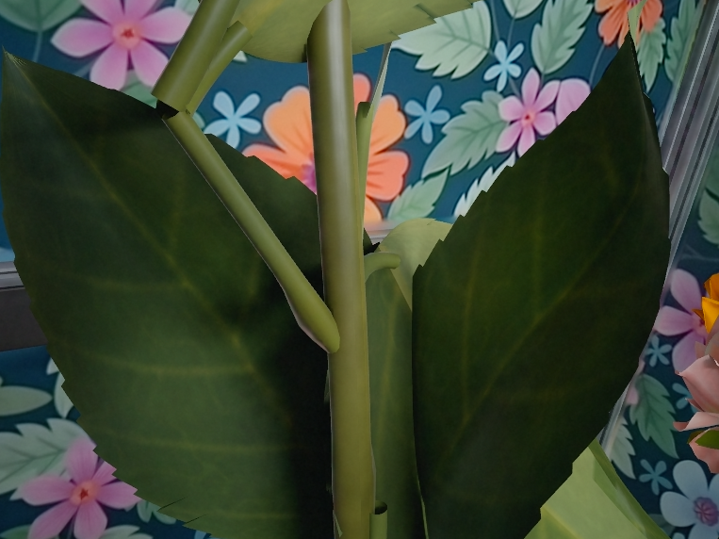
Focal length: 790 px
Which of the spot at pixel x=426, y=500 or the spot at pixel x=0, y=331 is the shorter distance from the camera? Tell me briefly. Looks like the spot at pixel x=426, y=500.
Which one's nearer, the spot at pixel x=87, y=144 or the spot at pixel x=215, y=59? Answer in a sentence. Pretty sure it's the spot at pixel x=215, y=59.
Tell me how far it is between the spot at pixel x=64, y=264 and the spot at pixel x=426, y=500. Tell me briefly. About 45 mm, straight-line.
depth from camera for the spot at pixel x=204, y=350
Tell me briefly. Depth: 87 mm.
